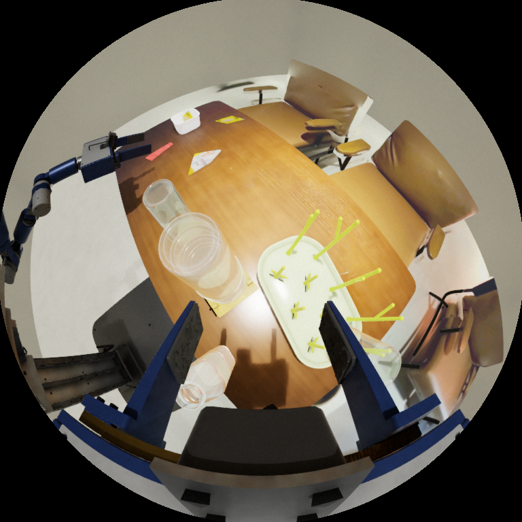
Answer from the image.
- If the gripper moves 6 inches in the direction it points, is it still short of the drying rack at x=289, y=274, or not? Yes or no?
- yes
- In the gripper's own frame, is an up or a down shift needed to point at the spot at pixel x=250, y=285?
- Shift down.
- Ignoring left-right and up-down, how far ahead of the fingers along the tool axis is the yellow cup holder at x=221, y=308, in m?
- 0.218 metres forward.
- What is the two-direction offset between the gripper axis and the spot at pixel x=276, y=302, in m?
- It's 0.032 metres right and 0.132 metres down.
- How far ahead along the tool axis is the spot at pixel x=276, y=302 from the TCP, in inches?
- Something like 8.5 inches.
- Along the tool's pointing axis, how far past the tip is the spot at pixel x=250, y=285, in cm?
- 25.2 centimetres.
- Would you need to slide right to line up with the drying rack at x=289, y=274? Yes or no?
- yes
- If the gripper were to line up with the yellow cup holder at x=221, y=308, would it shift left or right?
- Left, as far as I can tell.
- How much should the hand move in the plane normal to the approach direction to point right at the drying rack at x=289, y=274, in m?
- Shift 0.062 metres right and 0.084 metres down.
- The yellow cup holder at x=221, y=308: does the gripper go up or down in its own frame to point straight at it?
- The gripper should go down.
